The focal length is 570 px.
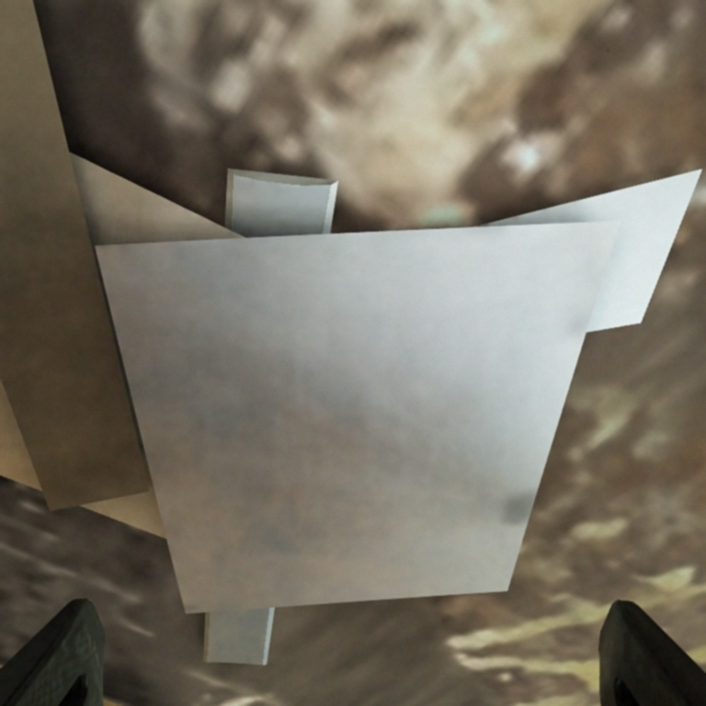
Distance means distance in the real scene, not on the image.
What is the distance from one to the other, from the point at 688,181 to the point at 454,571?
96 mm

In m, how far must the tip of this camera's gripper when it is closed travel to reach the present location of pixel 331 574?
0.025

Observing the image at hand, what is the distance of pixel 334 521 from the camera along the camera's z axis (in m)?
0.122

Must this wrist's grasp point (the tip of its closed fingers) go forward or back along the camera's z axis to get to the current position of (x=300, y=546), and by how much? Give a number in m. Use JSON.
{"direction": "forward", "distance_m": 0.018}

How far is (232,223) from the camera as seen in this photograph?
3.56 inches

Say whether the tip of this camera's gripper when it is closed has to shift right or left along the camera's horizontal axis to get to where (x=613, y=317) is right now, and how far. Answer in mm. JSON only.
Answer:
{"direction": "right", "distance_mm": 48}

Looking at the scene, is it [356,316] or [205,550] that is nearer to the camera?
[356,316]

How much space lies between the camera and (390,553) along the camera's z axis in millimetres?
130

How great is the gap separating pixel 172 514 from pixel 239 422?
0.028 m

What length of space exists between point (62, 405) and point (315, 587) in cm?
7.1

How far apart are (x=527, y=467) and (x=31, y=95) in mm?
106

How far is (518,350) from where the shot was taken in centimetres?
9.9

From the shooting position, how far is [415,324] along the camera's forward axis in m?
0.095

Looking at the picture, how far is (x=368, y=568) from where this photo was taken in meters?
0.132

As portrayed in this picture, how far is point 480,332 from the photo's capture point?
0.096 meters

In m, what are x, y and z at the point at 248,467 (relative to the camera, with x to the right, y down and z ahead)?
(-0.020, 0.022, 0.110)

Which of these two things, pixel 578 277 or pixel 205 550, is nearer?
pixel 578 277

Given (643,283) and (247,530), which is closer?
(643,283)

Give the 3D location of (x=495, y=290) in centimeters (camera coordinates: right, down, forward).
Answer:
(2.3, -1.0, 9.2)

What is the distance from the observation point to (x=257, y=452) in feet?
0.355

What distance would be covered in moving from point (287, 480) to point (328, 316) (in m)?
0.039

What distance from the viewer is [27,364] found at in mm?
100

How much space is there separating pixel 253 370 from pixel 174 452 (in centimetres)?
2.4

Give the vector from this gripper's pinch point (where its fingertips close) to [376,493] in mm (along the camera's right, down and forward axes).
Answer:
(6, -23, 10)

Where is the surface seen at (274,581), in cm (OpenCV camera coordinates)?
(-1.8, 5.3, 13.2)
